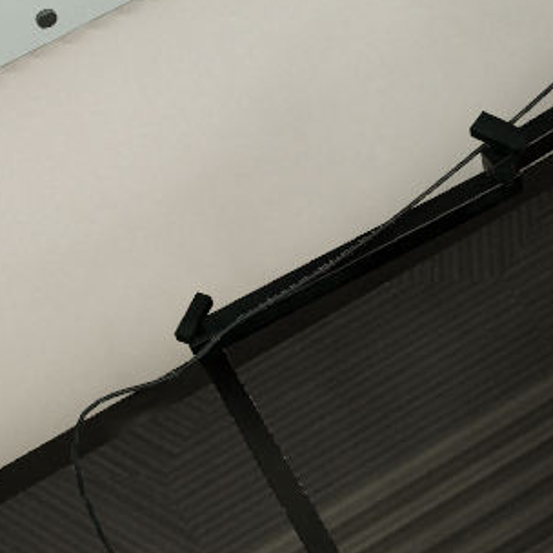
1. Determine the distance from the surface at (544,73) to the surface at (542,162). In m, please. A rough figure will do.
That's roughly 0.2 m.
2. What's the length of the vector from the surface at (88,148) to the surface at (453,206), in m? A rough figure will do.
Somewhere around 0.7 m.
3. the depth at the surface at (453,206), in m? A rough figure will do.
Close to 1.1 m.
4. How far does the surface at (415,48) sit from the surface at (382,446), in m? A rough figure will do.
About 0.6 m.
5. Estimate depth: the surface at (542,162). In m, please. A rough figure will do.
The depth is 2.1 m.
